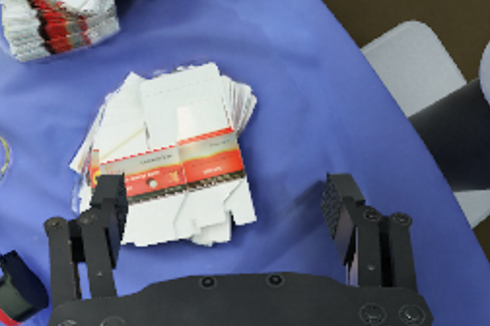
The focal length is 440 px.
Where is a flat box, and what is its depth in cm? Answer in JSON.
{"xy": [160, 189], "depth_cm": 40.2}
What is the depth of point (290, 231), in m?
0.40
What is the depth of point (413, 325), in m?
0.08
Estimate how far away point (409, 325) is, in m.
0.08
